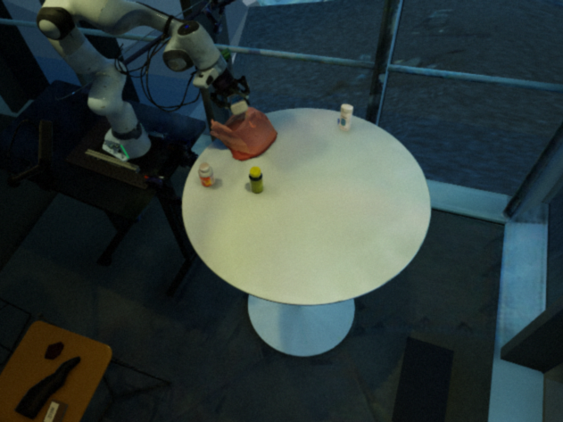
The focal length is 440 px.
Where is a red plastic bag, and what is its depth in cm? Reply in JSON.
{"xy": [259, 136], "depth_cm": 172.8}
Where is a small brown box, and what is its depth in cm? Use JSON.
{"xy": [53, 414], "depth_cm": 163.2}
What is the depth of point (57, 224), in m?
3.093
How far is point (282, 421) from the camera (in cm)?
217.6
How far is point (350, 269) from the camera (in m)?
1.443
